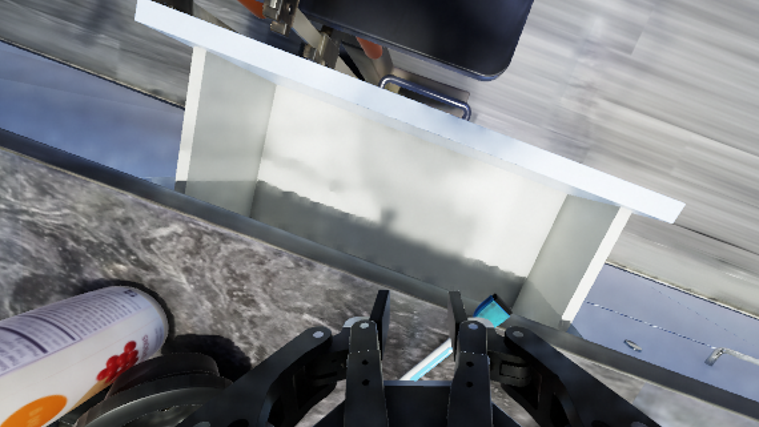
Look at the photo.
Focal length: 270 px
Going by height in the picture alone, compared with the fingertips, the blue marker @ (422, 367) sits lower.
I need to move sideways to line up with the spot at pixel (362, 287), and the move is 2 in left.
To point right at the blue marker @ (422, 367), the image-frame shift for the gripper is down.
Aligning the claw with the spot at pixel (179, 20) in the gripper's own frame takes 8 in left and 8 in up.
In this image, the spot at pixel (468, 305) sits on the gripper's right.
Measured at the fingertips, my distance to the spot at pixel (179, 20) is 12 in.
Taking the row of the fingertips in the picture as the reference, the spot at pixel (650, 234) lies above it.
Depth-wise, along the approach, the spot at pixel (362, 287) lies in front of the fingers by 2 in.
